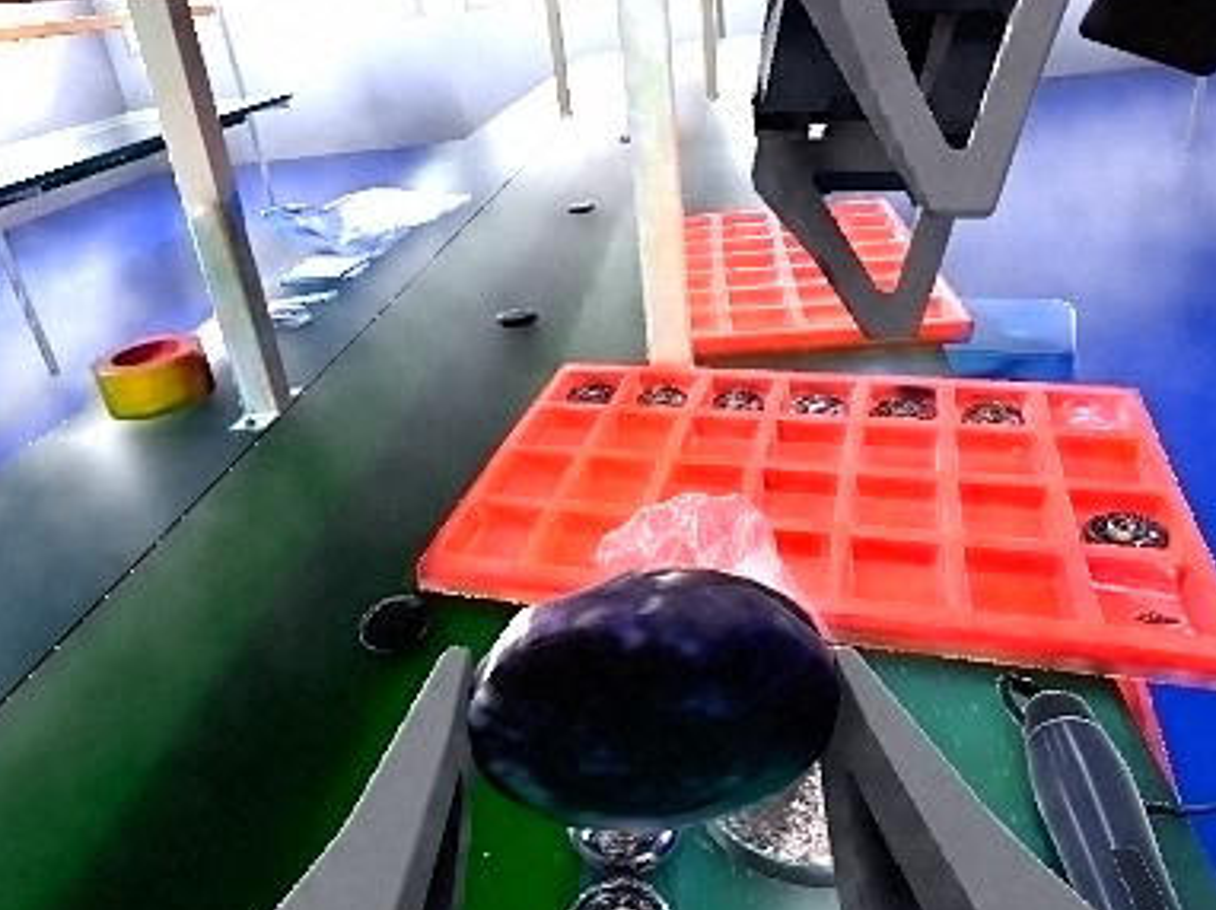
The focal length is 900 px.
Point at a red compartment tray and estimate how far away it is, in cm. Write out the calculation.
Location: (924, 561)
Endpoints: (497, 454), (1203, 543)
Size in pixels = sqrt((1203 - 497)**2 + (543 - 454)**2) = 712 px
Actual size ~ 51.2 cm
Depth = focal length * actual size / size in pixels = 900 * 51.2 / 712 = 64.7 cm
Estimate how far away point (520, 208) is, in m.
1.730
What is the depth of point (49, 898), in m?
0.466
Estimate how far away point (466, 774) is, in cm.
11.5
